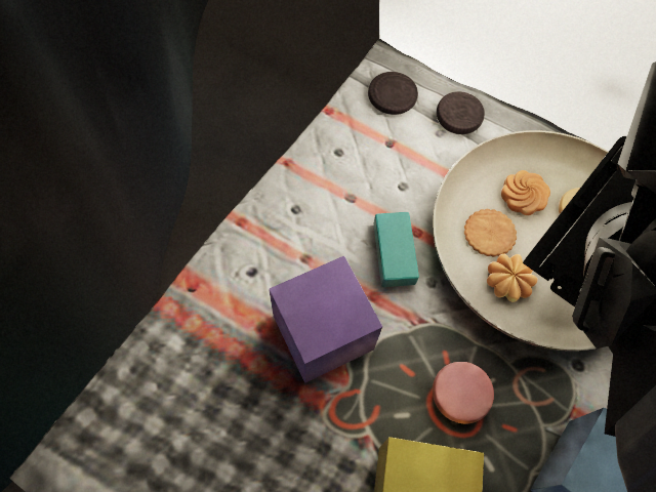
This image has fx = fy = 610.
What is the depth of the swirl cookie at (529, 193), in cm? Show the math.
Real size ≈ 3.9 cm
Edges: (503, 185), (548, 200)
Size in the image = √((548 − 503)² + (200 − 185)²) = 47 px
Distance = focal length × real size / size in the image = 610 × 3.9 / 47 = 50.6 cm
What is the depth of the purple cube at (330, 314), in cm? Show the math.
Real size ≈ 6.9 cm
Edges: (284, 337), (366, 298)
Size in the image = √((366 − 284)² + (337 − 298)²) = 91 px
Distance = focal length × real size / size in the image = 610 × 6.9 / 91 = 46.3 cm
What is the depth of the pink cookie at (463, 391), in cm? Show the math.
Real size ≈ 4.5 cm
Edges: (463, 362), (463, 423)
Size in the image = 423 − 362 = 61 px
Distance = focal length × real size / size in the image = 610 × 4.5 / 61 = 45.0 cm
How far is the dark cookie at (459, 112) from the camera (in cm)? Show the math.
Real size ≈ 4.5 cm
Edges: (435, 112), (484, 112)
Size in the image = 484 − 435 = 49 px
Distance = focal length × real size / size in the image = 610 × 4.5 / 49 = 56.0 cm
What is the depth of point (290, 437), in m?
0.446
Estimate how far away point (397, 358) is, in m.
0.472
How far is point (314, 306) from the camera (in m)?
0.423
